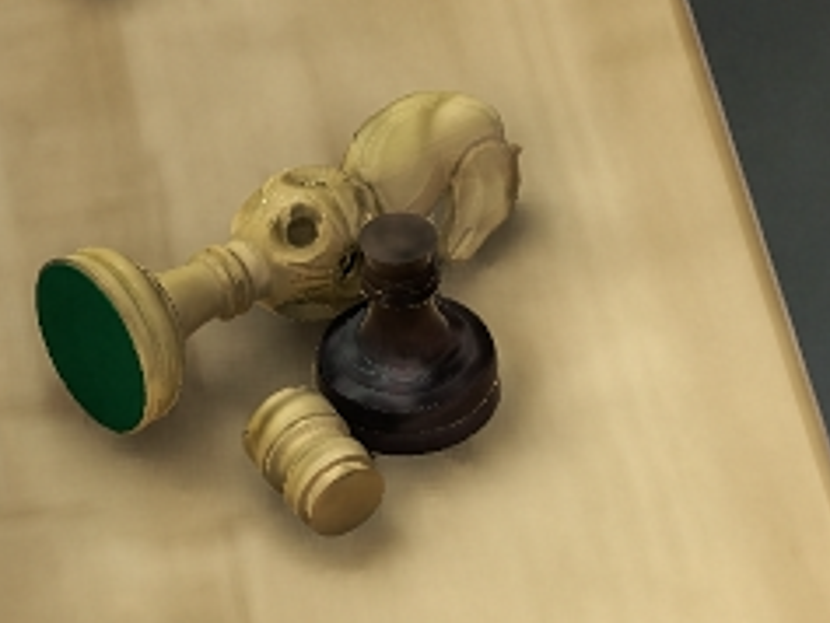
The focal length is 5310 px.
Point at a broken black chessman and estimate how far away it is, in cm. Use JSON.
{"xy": [372, 372], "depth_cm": 86.1}
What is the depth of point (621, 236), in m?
0.905
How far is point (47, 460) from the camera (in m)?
0.865
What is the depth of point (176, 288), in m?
0.864
